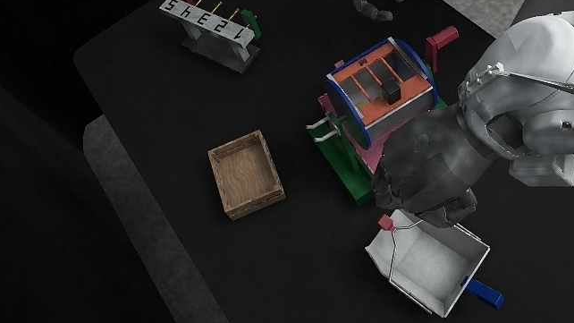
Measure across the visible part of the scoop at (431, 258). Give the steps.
Real size ≈ 17.7 cm
Opposite edges: (378, 218), (498, 309)
Size in the image = √((498 − 378)² + (309 − 218)²) = 151 px
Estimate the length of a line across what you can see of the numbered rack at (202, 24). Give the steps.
Real size ≈ 19.4 cm
Opposite edges: (161, 5), (260, 51)
Size in the image = √((260 − 161)² + (51 − 5)²) = 109 px
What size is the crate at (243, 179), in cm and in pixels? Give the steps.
Real size ≈ 11.7 cm
Opposite edges: (232, 141), (257, 210)
Size in the image = √((257 − 232)² + (210 − 141)²) = 73 px
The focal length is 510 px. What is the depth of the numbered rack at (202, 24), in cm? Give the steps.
Depth = focal length × real size ÷ size in the image = 510 × 19.4 ÷ 109 = 90.8 cm
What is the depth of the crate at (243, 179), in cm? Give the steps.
Depth = focal length × real size ÷ size in the image = 510 × 11.7 ÷ 73 = 81.7 cm
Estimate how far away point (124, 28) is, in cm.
102.9
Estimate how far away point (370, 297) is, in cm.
68.0
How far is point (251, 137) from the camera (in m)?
0.81
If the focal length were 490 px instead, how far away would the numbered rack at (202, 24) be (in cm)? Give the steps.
Depth = focal length × real size ÷ size in the image = 490 × 19.4 ÷ 109 = 87.2 cm
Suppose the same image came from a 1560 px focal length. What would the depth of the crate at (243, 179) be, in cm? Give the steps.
Depth = focal length × real size ÷ size in the image = 1560 × 11.7 ÷ 73 = 250.0 cm
